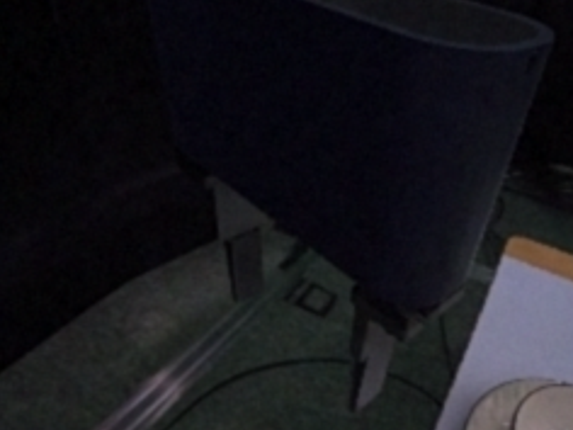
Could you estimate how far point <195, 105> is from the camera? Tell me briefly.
Close to 19.8 centimeters.
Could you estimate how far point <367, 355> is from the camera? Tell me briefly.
Close to 18.8 centimeters.
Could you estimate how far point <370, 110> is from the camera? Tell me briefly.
Close to 11.9 centimeters.
